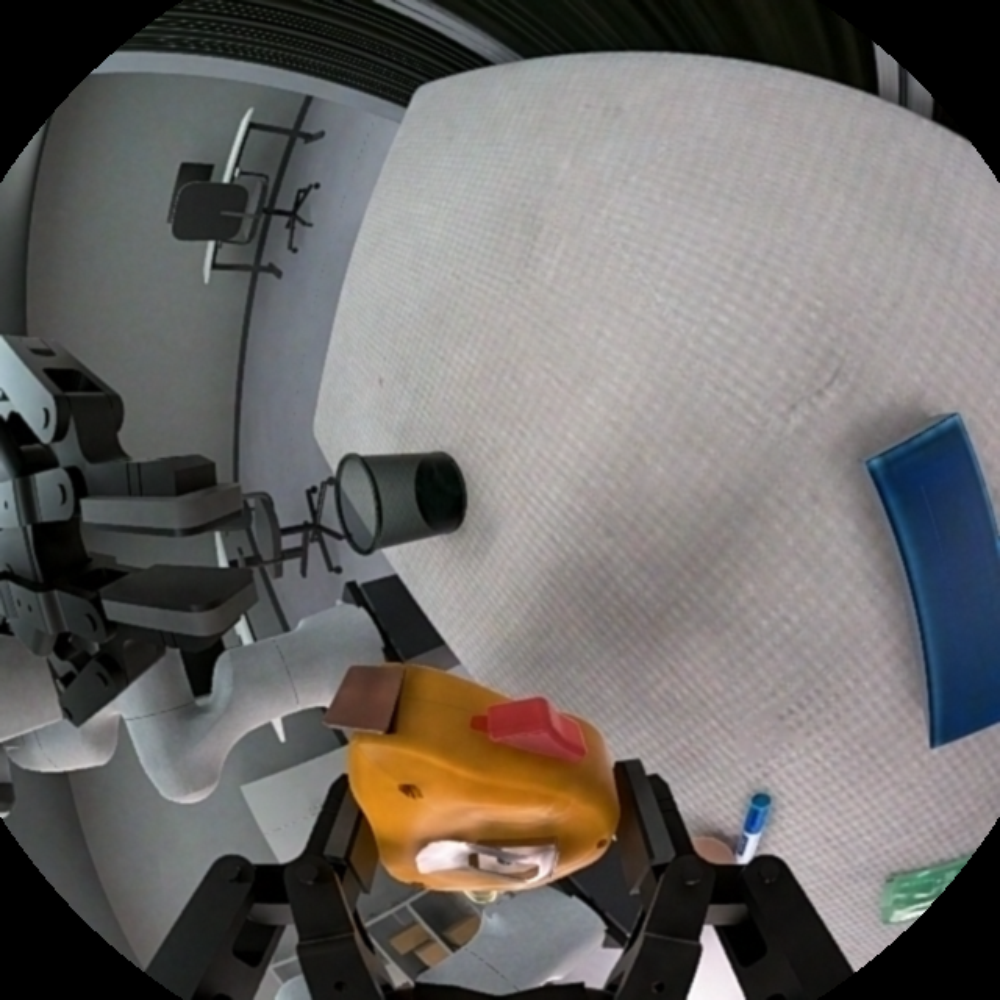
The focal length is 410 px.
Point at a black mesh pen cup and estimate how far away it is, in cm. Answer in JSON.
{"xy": [382, 502], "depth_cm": 30.4}
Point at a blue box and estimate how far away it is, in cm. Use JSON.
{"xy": [925, 474], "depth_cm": 10.2}
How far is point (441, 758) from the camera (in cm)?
6.9
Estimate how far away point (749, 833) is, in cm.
18.3
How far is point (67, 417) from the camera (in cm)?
5.4
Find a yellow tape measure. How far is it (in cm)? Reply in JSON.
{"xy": [474, 794], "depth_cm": 7.0}
